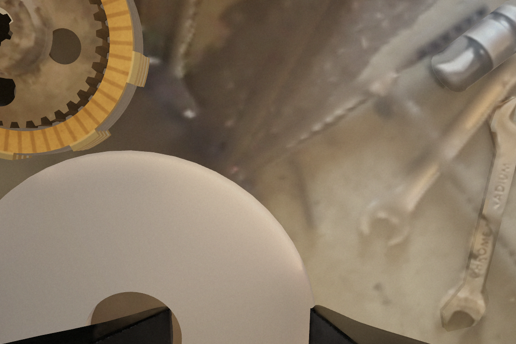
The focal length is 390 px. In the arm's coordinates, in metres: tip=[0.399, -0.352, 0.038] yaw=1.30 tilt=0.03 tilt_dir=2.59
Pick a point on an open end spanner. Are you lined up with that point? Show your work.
Open end spanner: at (508, 142)
Going straight down, the gripper lands at: (246, 243)
Error right in the image ≈ 0.146 m
Error up in the image ≈ 0.060 m
Image right, in the arm's axes = (cos(yaw), sin(yaw)) = (cos(1.30), sin(1.30)) = (0.267, 0.964)
Image up, in the arm's axes = (-sin(yaw), cos(yaw)) = (-0.964, 0.267)
Move = error right * image right + error up * image up = 0.146 * (0.267, 0.964) + 0.060 * (-0.964, 0.267) = (-0.019, 0.157) m
New position = tip + move = (0.399, -0.352) + (-0.019, 0.157) = (0.380, -0.195) m
Distance to move = sqrt((-0.019)^2 + 0.157^2) = 0.158 m
Lined up (within 0.02 m)? 0.158 >= 0.02, so no
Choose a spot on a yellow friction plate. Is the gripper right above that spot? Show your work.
Yellow friction plate: at (117, 73)
Going straight down, the gripper lands at: (246, 243)
Error right in the image ≈ -0.064 m
Error up in the image ≈ 0.093 m
Image right, in the arm's axes = (cos(yaw), sin(yaw)) = (cos(1.30), sin(1.30)) = (0.267, 0.964)
Image up, in the arm's axes = (-sin(yaw), cos(yaw)) = (-0.964, 0.267)
Move = error right * image right + error up * image up = -0.064 * (0.267, 0.964) + 0.093 * (-0.964, 0.267) = (-0.107, -0.037) m
New position = tip + move = (0.399, -0.352) + (-0.107, -0.037) = (0.292, -0.389) m
Distance to move = sqrt((-0.107)^2 + (-0.037)^2) = 0.113 m
Lined up (within 0.02 m)? 0.113 >= 0.02, so no
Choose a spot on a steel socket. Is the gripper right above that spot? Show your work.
Steel socket: at (476, 60)
Going straight down, the gripper lands at: (246, 243)
Error right in the image ≈ 0.112 m
Error up in the image ≈ 0.100 m
Image right, in the arm's axes = (cos(yaw), sin(yaw)) = (cos(1.30), sin(1.30)) = (0.267, 0.964)
Image up, in the arm's axes = (-sin(yaw), cos(yaw)) = (-0.964, 0.267)
Move = error right * image right + error up * image up = 0.112 * (0.267, 0.964) + 0.100 * (-0.964, 0.267) = (-0.066, 0.135) m
New position = tip + move = (0.399, -0.352) + (-0.066, 0.135) = (0.333, -0.217) m
Distance to move = sqrt((-0.066)^2 + 0.135^2) = 0.150 m
Lined up (within 0.02 m)? 0.150 >= 0.02, so no
